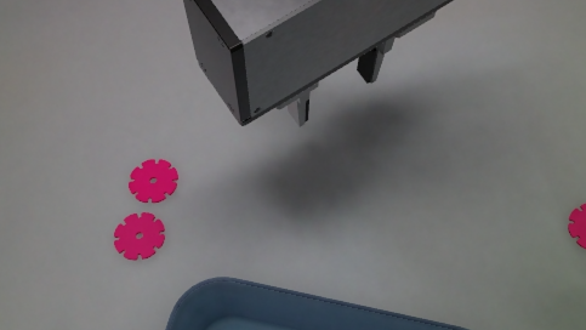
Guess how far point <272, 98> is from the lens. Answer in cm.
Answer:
About 40.6 centimetres from the camera.
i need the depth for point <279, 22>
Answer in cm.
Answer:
Approximately 34.2 centimetres.
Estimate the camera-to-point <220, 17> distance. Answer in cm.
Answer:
It's 34.3 centimetres away.
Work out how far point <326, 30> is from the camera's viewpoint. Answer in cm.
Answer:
Approximately 37.6 centimetres.
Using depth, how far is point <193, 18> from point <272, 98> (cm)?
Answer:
About 6.1 centimetres apart.
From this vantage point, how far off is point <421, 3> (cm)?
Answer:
Approximately 41.6 centimetres.
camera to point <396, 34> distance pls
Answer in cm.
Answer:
Somewhere near 43.2 centimetres.
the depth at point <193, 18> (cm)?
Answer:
It's roughly 36.9 centimetres from the lens.
